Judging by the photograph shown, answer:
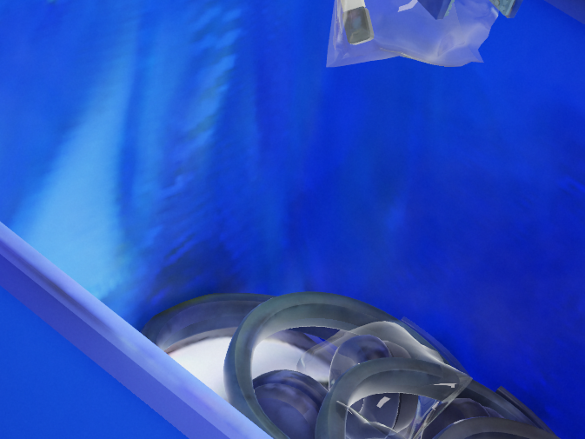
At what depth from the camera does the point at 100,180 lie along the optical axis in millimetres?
2188

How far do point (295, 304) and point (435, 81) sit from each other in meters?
0.170

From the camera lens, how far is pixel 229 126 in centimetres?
226.2

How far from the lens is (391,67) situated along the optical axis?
225.1 cm

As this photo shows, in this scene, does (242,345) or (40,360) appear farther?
(242,345)

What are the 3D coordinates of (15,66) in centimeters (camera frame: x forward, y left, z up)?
(208.2, 16.5, 9.1)

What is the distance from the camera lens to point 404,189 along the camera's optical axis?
2272mm

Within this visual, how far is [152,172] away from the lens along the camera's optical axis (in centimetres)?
222.4

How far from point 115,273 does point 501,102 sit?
27.3 centimetres

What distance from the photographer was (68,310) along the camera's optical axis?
1722mm

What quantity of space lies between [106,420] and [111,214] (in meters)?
0.491

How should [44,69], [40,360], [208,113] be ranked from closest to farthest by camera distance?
[40,360]
[44,69]
[208,113]

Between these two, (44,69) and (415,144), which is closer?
(44,69)

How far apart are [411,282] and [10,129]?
0.324 meters

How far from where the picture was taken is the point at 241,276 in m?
2.343

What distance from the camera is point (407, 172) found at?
2.267 meters

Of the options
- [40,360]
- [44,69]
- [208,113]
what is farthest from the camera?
[208,113]

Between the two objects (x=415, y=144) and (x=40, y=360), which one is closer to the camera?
(x=40, y=360)

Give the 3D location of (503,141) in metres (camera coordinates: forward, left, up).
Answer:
(2.200, -0.133, 0.049)

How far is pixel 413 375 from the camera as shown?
86.88 inches

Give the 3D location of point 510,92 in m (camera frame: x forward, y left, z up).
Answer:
(2.186, -0.137, 0.080)

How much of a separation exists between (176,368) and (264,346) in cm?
64.3

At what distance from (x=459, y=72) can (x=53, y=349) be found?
540mm
